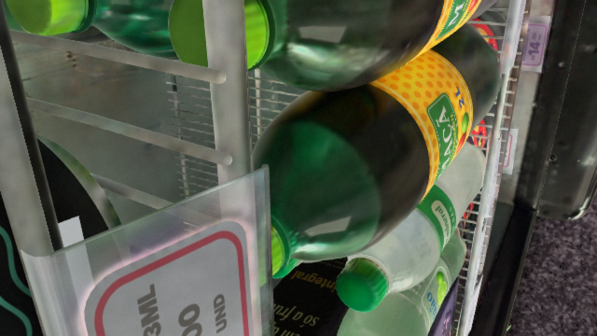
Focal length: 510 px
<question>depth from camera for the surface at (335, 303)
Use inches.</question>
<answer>Approximately 19.7 in.</answer>
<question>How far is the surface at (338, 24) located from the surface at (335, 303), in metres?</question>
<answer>Approximately 0.364 m.</answer>
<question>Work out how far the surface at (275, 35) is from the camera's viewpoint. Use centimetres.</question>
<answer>Approximately 17.2 cm.</answer>
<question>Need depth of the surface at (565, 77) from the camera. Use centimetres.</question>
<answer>Approximately 74.4 cm.</answer>
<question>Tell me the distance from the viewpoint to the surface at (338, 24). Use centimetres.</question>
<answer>Approximately 18.8 cm.</answer>
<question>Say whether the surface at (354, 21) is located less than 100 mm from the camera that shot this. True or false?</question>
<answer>False.</answer>
